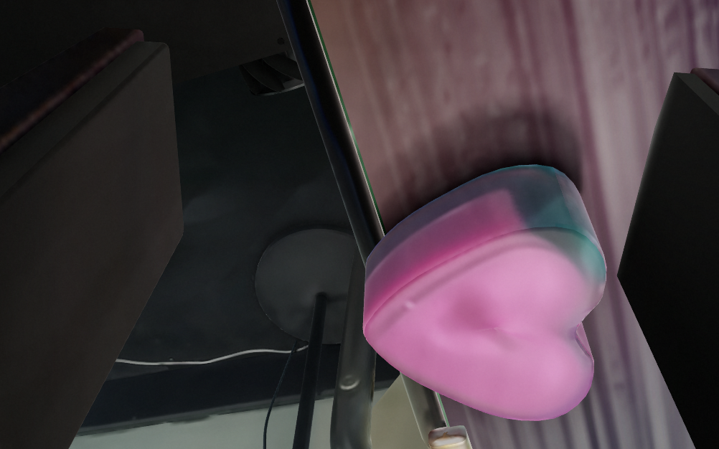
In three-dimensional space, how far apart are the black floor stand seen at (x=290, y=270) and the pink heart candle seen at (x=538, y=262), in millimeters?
1345 millimeters
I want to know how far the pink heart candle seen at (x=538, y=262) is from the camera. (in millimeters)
123 millimeters
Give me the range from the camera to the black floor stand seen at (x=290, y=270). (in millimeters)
1454 millimeters
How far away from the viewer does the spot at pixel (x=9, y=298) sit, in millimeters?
44 millimeters
